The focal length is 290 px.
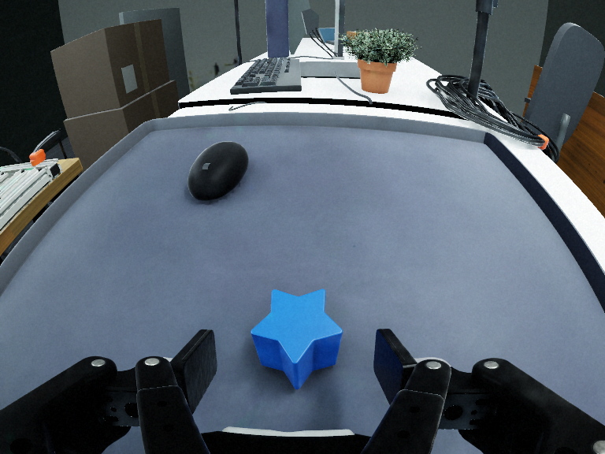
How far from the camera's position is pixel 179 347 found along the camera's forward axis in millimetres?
161

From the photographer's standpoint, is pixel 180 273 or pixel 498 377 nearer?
pixel 498 377

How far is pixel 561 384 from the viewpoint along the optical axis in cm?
12.0

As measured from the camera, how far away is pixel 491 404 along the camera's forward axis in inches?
2.48

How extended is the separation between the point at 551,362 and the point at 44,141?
817 mm

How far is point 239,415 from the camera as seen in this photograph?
131 mm

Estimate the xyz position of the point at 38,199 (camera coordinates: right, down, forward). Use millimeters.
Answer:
(-488, -52, 381)

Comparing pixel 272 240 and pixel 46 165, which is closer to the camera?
pixel 272 240

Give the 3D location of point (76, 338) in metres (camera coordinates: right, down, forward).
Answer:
(-0.165, 0.081, 0.156)

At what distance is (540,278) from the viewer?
19.2 cm

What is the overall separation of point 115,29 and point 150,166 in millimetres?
1410

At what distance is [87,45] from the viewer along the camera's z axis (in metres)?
1.02

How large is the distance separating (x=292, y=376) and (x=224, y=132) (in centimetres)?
38.4

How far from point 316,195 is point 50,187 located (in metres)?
0.51

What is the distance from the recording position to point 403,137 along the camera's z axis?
0.40 m

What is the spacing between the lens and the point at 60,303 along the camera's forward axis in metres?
0.18

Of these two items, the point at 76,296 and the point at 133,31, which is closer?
the point at 76,296
